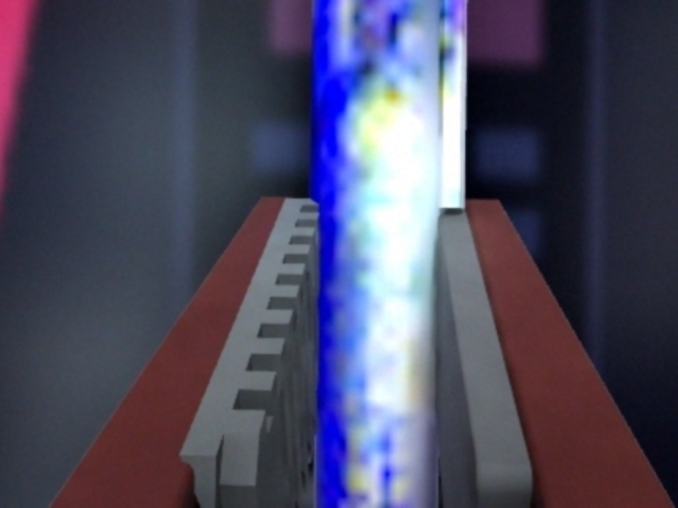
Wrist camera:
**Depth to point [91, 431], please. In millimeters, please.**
82 mm

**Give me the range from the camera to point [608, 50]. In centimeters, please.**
8.8 cm

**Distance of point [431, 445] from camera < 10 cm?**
yes

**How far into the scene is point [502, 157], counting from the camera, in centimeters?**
8.7 cm

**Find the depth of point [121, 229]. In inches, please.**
3.3 in

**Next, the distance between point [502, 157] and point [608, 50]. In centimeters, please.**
2.0 cm

